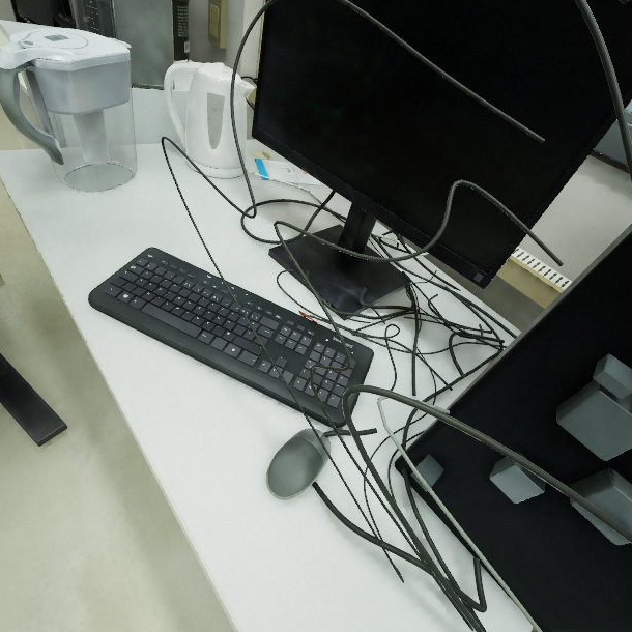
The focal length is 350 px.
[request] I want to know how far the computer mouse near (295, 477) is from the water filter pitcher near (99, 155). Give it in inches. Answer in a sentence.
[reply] My estimate is 28.7in.
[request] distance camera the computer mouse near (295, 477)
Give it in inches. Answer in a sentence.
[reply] It's roughly 16.5in from the lens.
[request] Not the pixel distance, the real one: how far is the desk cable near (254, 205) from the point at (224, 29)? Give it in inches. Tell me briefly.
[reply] Just about 43.7in.
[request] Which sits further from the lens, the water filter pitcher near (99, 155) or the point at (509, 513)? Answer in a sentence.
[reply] The water filter pitcher near (99, 155) is further.
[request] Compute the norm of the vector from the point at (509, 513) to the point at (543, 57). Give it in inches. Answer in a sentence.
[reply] My estimate is 19.6in.
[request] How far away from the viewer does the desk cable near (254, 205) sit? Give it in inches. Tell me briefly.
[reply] Around 11.4in.
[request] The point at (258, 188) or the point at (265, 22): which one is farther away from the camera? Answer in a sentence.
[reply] I think the point at (258, 188).
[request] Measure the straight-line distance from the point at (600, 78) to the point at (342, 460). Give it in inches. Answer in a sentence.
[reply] I get 21.1in.
